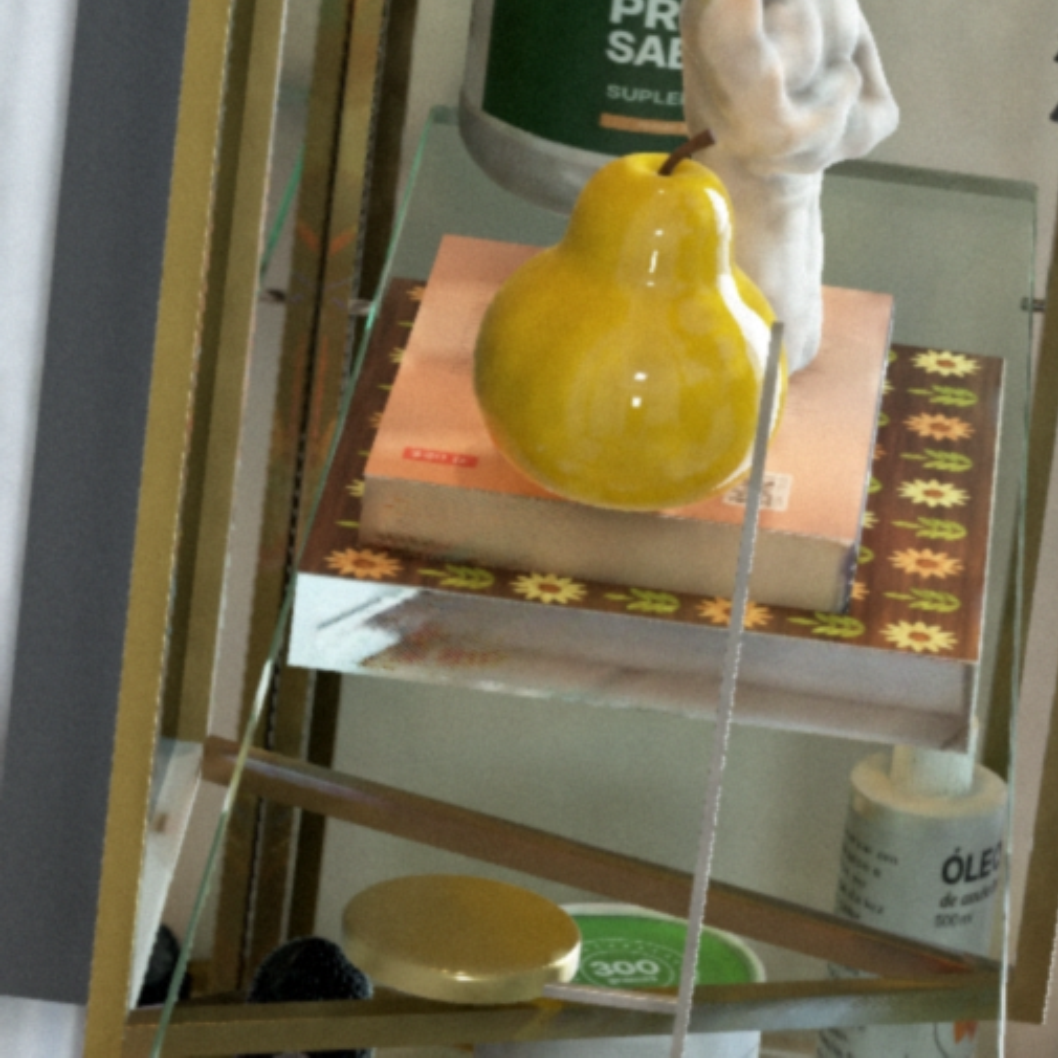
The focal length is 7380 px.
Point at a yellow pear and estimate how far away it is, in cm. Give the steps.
Position in the image: (677, 359)
Edge pixels: (574, 206), (674, 508)
Span in pixels = √((674 − 574)² + (508 − 206)²) = 318 px
Real span ≈ 9.8 cm
Depth = focal length × real span ÷ span in pixels = 7380 × 9.8 ÷ 318 = 227.4 cm
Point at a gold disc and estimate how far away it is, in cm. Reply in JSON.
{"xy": [449, 941], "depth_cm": 206.8}
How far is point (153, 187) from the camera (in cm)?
208.5
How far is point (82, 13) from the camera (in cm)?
206.9
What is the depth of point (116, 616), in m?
2.127
